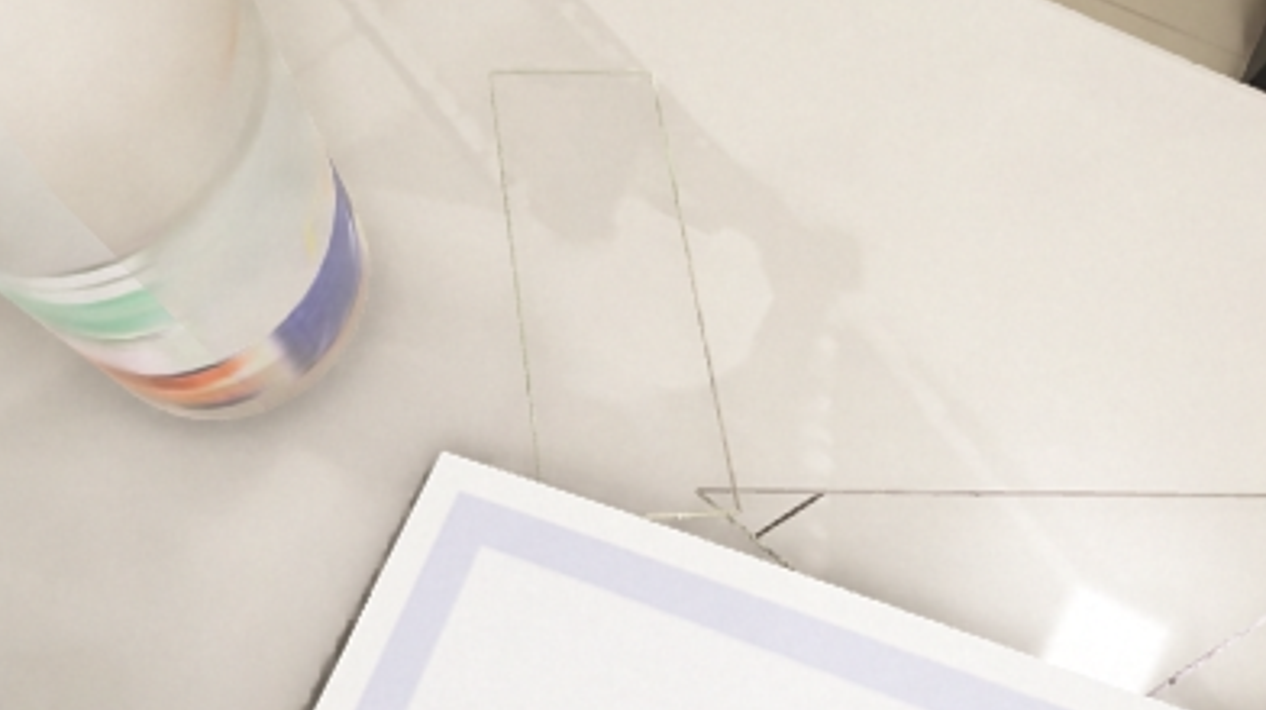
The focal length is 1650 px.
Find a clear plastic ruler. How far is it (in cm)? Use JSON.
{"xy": [631, 363], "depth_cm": 44.3}
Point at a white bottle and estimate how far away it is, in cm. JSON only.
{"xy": [8, 111], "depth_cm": 25.4}
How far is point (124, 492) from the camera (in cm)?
44.7
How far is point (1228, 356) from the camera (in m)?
0.435
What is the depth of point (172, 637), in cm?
43.5
